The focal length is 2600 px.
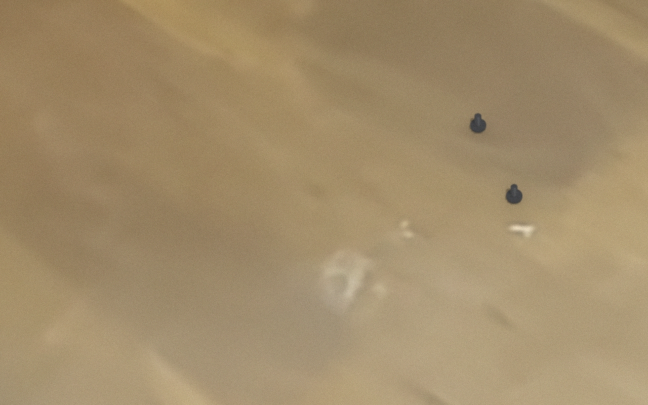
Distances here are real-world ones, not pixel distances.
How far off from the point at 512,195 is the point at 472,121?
0.029 metres

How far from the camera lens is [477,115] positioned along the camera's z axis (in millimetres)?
734

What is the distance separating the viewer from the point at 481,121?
73.8 centimetres

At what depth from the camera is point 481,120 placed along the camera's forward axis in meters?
0.735

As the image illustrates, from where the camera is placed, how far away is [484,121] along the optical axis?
0.738 meters

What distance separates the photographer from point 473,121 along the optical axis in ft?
2.422

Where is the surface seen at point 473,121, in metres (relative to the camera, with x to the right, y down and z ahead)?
(0.042, -0.023, 0.738)

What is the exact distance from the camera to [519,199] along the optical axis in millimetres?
720

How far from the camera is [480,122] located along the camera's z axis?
73.6cm

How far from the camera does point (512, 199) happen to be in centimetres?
72.0

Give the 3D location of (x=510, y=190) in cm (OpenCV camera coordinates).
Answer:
(5.2, -0.3, 72.2)

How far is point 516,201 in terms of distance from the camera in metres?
0.720

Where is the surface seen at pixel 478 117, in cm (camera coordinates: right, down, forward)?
(4.4, -2.4, 73.4)
